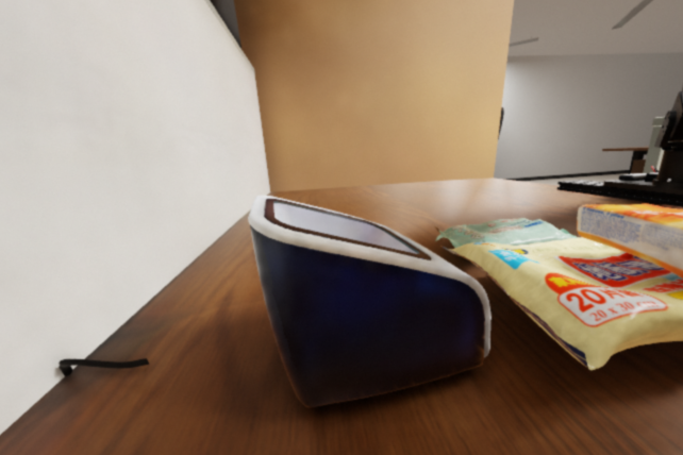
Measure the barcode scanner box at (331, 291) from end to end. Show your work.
Actual span ≈ 8.2 cm
Edges: (266, 306), (452, 265)
Span in the image = √((452 − 266)² + (306 − 265)²) = 190 px
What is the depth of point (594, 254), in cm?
19.5
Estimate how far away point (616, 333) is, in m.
0.111
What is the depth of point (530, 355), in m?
0.145
